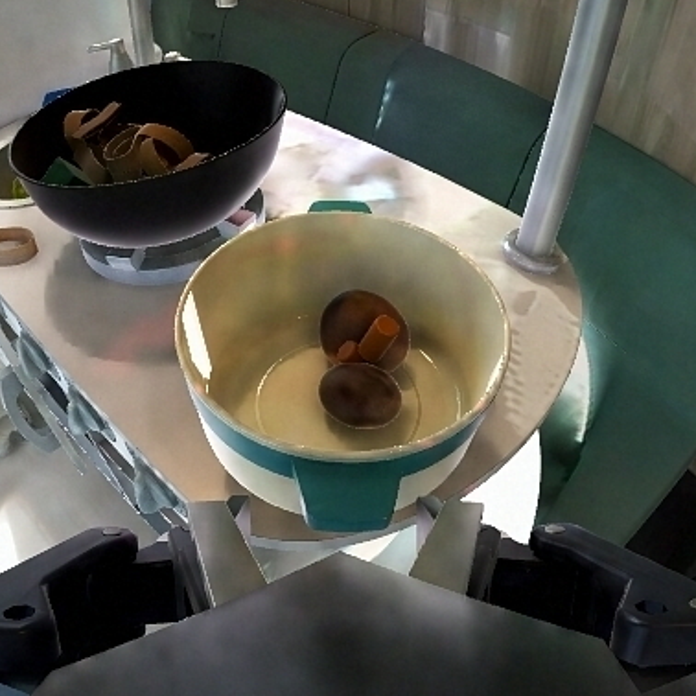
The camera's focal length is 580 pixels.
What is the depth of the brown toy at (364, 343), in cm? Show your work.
True span ≈ 5.9 cm
Endpoints: (364, 291), (364, 428)
Span in the image = 428 - 291 = 137 px
Distance = focal length · true span / span in the image = 580 · 5.9 / 137 = 25.0 cm
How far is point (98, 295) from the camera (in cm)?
34.1
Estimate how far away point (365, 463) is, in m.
0.178
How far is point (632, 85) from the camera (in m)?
1.154
